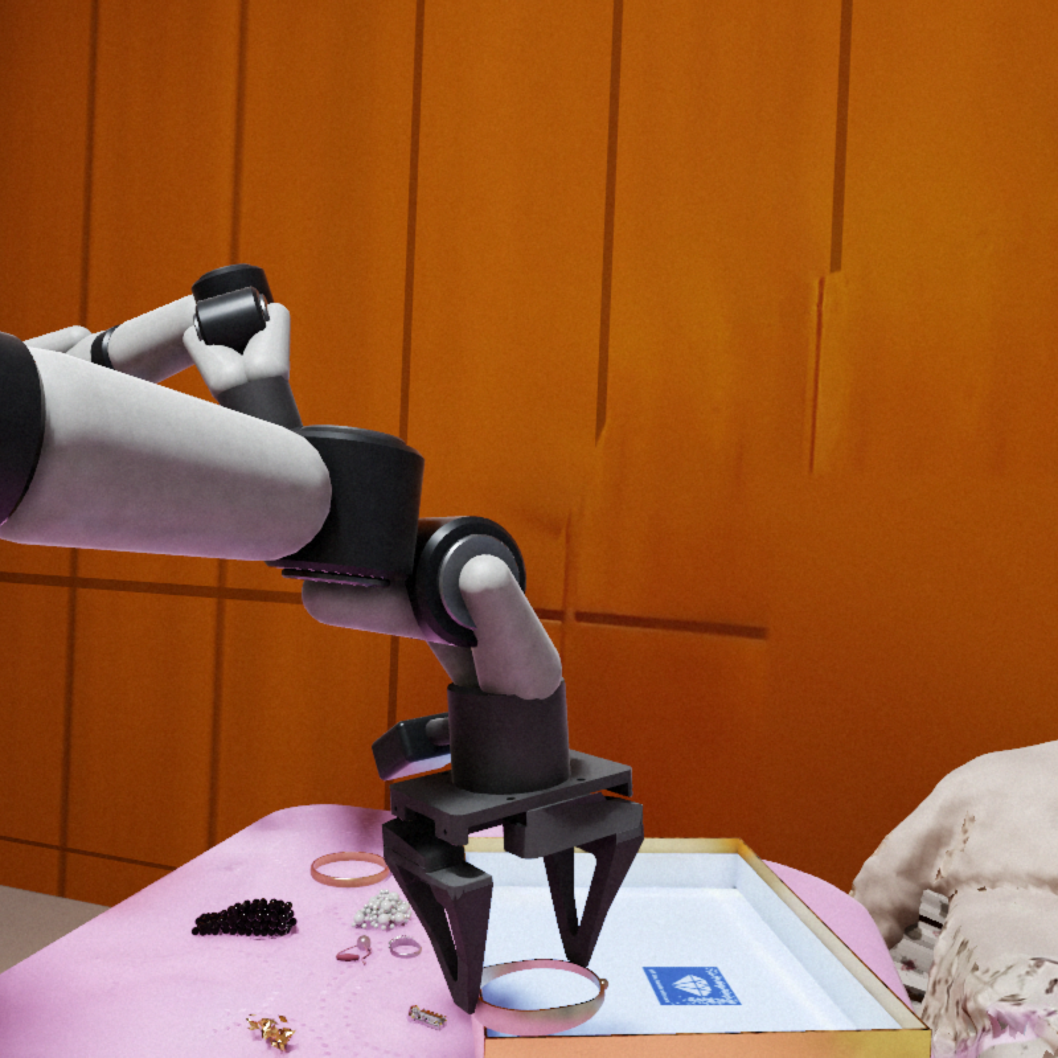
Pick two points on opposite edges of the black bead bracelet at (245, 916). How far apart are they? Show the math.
Physical size ~ 7.3 cm
Endpoints: (198, 916), (296, 918)
Size in pixels = sqrt((296 - 198)**2 + (918 - 916)**2) = 98 px
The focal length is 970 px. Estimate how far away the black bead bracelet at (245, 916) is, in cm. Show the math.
Distance from the camera = focal length * physical size / size in pixels = 970 * 7.3 / 98 = 72.3 cm
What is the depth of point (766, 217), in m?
1.692
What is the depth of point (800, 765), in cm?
166.9
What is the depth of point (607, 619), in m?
1.777
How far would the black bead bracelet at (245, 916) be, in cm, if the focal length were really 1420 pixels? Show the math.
Distance from the camera = focal length * physical size / size in pixels = 1420 * 7.3 / 98 = 105.8 cm
